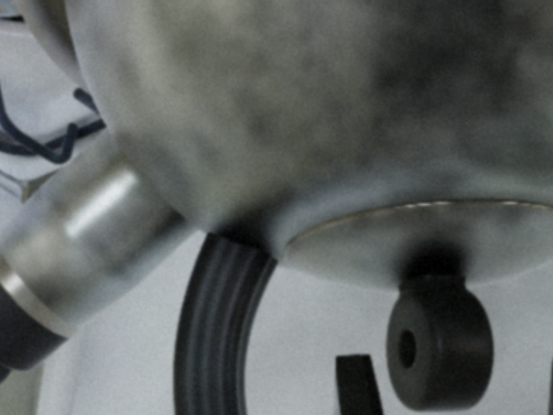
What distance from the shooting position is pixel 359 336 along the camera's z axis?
0.470 metres

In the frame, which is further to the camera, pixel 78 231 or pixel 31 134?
pixel 31 134

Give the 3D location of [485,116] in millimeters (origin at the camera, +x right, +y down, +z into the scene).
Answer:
(39, -17, 154)

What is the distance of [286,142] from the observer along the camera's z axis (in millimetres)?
165

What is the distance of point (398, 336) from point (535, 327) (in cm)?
23.3

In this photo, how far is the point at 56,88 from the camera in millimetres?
528

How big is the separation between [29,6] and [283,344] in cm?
31.8

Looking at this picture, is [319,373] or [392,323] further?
[319,373]

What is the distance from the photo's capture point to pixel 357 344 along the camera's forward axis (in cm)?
46.9

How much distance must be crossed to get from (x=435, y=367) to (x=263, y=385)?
0.321 meters

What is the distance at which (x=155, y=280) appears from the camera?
594 millimetres

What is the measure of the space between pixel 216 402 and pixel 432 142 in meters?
0.087

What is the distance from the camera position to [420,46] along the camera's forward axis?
147mm

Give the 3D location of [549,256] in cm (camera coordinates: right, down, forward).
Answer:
(6.6, 1.2, 19.8)

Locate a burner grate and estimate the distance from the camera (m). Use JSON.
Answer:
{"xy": [12, 133], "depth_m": 0.478}

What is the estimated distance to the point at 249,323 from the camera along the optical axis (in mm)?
215

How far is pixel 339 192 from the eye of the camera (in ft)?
0.564

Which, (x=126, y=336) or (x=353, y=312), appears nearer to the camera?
(x=353, y=312)
